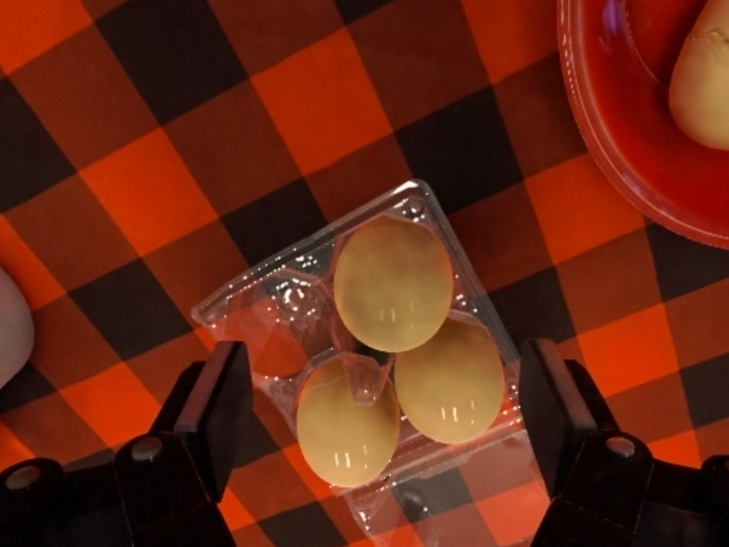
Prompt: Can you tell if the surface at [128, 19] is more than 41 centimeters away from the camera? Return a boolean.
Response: False

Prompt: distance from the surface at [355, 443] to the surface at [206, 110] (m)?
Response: ~0.140 meters.

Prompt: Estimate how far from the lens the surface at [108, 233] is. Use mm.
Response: ~238 millimeters.

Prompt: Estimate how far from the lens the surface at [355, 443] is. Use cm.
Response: ~20.4 centimeters.

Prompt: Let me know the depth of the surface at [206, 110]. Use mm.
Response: ~216 millimeters.

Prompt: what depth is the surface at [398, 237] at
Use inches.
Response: ~7.4 inches.

